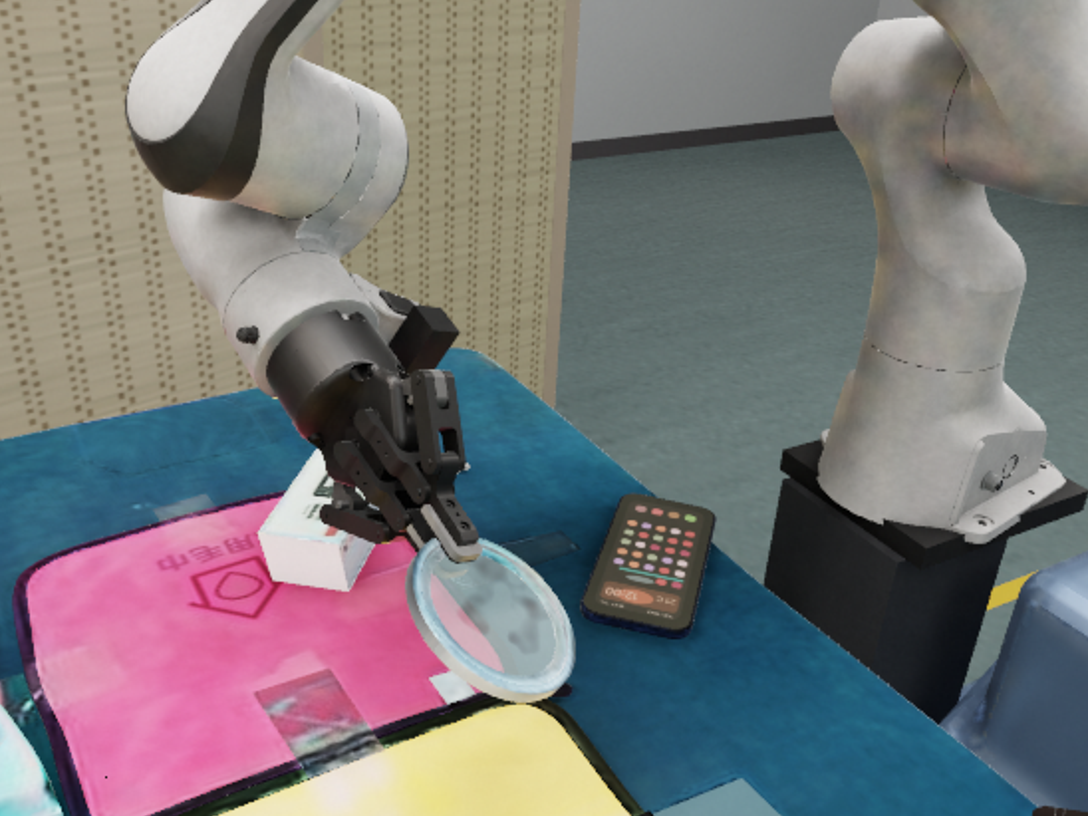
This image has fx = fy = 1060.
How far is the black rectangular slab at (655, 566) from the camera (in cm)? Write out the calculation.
True size: about 8.4 cm
Endpoints: (598, 553), (704, 577)
Apparent size = sqrt((704 - 598)^2 + (577 - 553)^2) = 109 px
Depth = focal length * true size / apparent size = 1060 * 8.4 / 109 = 81.7 cm
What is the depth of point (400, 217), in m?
1.74
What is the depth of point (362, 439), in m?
0.63
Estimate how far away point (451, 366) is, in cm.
115.1
